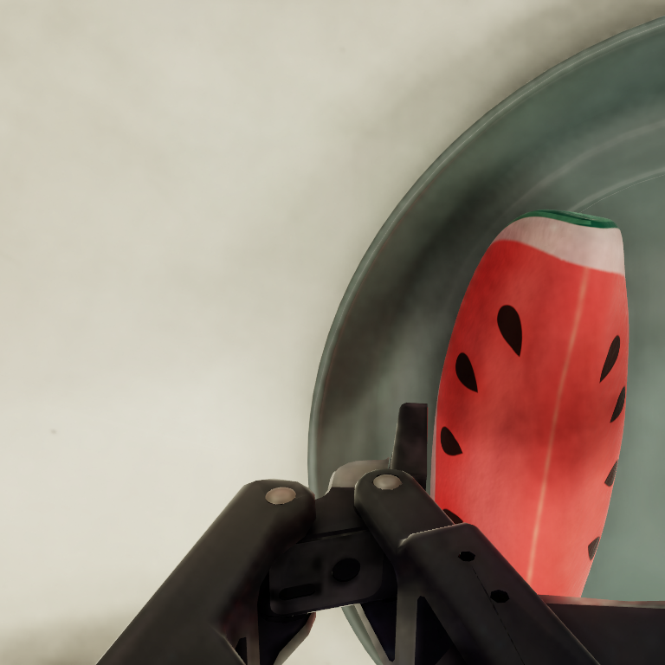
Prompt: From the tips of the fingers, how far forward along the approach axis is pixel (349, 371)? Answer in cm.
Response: 2.3 cm ahead.

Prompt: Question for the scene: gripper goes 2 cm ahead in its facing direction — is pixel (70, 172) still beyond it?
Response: Yes

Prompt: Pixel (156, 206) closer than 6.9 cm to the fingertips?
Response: No

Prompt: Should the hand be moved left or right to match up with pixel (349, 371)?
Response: It's left for pixel (349, 371).

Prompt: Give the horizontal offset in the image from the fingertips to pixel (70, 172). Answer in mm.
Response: That's 139 mm to the left.

